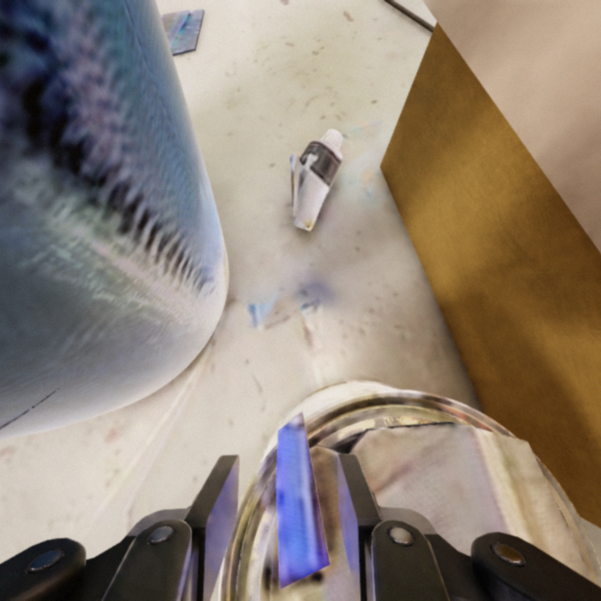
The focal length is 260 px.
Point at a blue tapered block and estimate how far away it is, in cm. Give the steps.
Location: (293, 462)
Edge pixels: (276, 500), (318, 498)
Size in the image = √((318 - 276)² + (500 - 498)²) = 42 px
Actual size ≈ 1.6 cm
Depth = focal length · actual size / size in the image = 260 · 1.6 / 42 = 9.9 cm
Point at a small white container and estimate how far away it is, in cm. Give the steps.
Location: (309, 172)
Edge pixels: (292, 212), (325, 140)
Size in the image = √((325 - 292)² + (212 - 140)²) = 79 px
Actual size ≈ 6.6 cm
Depth = focal length · actual size / size in the image = 260 · 6.6 / 79 = 21.7 cm
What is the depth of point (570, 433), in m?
0.134
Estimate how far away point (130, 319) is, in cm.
9.8
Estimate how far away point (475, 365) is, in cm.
19.3
